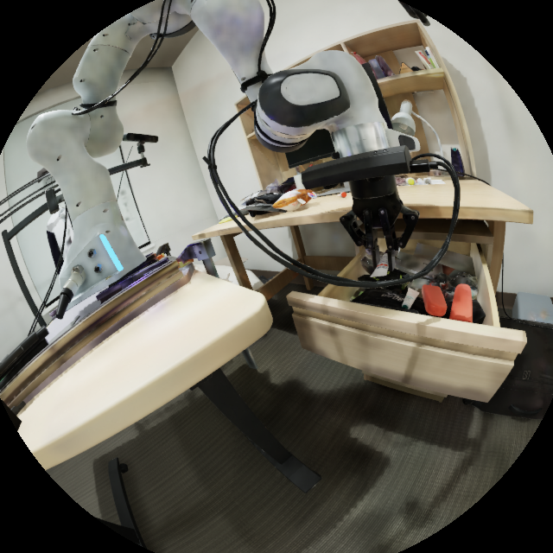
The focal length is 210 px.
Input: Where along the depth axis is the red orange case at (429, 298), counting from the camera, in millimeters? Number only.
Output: 292
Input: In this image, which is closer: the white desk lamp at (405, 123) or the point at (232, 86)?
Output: white desk lamp at (405, 123)
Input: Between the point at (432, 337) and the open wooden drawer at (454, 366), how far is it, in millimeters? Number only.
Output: 64
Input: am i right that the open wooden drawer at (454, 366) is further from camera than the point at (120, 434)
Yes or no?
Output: No
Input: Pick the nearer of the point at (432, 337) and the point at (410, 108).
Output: point at (432, 337)
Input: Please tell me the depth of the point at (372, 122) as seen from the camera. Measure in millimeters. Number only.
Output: 195
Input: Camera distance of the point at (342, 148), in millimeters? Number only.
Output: 234
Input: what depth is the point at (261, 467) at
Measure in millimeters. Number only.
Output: 558
